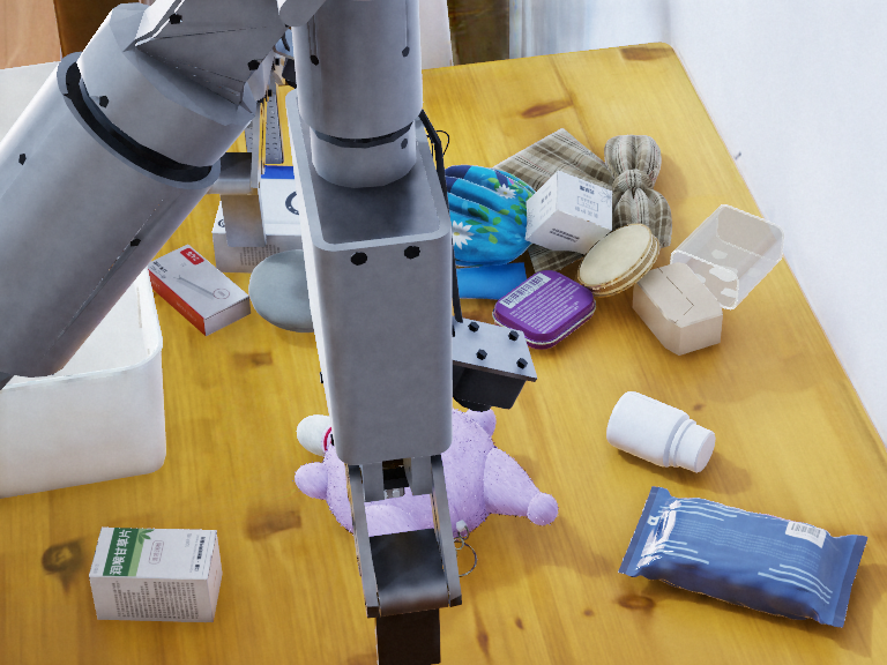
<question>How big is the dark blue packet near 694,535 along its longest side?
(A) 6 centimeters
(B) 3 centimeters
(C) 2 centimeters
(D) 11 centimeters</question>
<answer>(D)</answer>
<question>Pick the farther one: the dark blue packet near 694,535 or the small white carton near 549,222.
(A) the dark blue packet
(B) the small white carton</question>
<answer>(B)</answer>
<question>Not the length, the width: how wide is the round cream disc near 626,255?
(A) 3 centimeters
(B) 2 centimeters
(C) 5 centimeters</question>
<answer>(C)</answer>
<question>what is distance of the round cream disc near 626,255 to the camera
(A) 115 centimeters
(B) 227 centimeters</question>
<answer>(A)</answer>
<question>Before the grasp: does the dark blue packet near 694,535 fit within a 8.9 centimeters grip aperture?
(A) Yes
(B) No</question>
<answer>(A)</answer>
